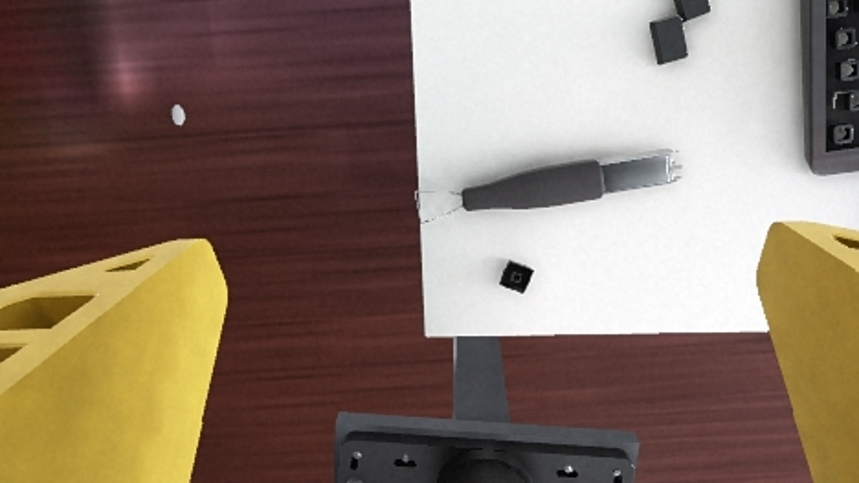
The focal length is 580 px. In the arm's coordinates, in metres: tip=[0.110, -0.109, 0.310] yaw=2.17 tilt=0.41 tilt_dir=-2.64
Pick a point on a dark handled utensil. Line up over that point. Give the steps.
Dark handled utensil: at (535, 188)
Going straight down, the gripper lands at: (463, 102)
Gap right in the picture ≈ 0.041 m
Gap up in the picture ≈ -0.052 m
Picture right, in the arm's axes = (cos(yaw), sin(yaw)) = (cos(2.17), sin(2.17)) = (-0.564, 0.826)
Picture up, in the arm's axes = (-sin(yaw), cos(yaw)) = (-0.826, -0.564)
Move = gap right * picture right + gap up * picture up = 0.041 * (-0.564, 0.826) + (-0.052) * (-0.826, -0.564) = (0.020, 0.063) m
Target = tip + move = (0.110, -0.109) + (0.020, 0.063) = (0.130, -0.046) m
Length of the move = sqrt(0.020^2 + 0.063^2) = 0.066 m
Lined up to begin with (within 0.02 m)? 0.066 >= 0.02, so no
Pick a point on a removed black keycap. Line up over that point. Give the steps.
Removed black keycap: at (694, 4)
Going straight down, the gripper lands at: (463, 102)
Gap right in the picture ≈ 0.138 m
Gap up in the picture ≈ 0.052 m
Picture right, in the arm's axes = (cos(yaw), sin(yaw)) = (cos(2.17), sin(2.17)) = (-0.564, 0.826)
Picture up, in the arm's axes = (-sin(yaw), cos(yaw)) = (-0.826, -0.564)
Move = gap right * picture right + gap up * picture up = 0.138 * (-0.564, 0.826) + 0.052 * (-0.826, -0.564) = (-0.121, 0.085) m
Target = tip + move = (0.110, -0.109) + (-0.121, 0.085) = (-0.011, -0.024) m
Length of the move = sqrt((-0.121)^2 + 0.085^2) = 0.148 m
Lined up to begin with (within 0.02 m)? 0.148 >= 0.02, so no
